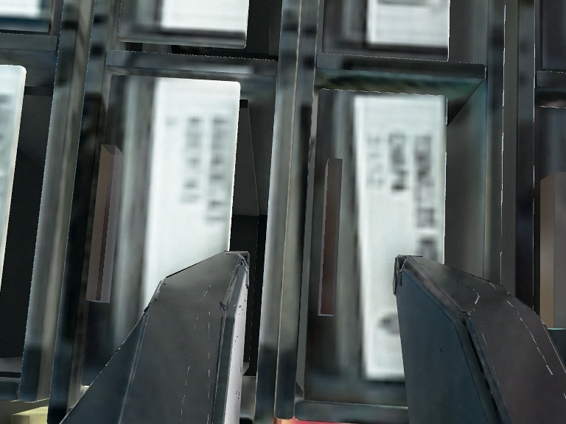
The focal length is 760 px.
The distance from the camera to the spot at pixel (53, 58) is 12.0 cm.
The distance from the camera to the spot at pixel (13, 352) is 16.7 cm.
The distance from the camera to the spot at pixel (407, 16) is 12.1 cm.
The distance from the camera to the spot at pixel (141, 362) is 6.5 cm.
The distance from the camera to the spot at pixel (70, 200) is 12.0 cm.
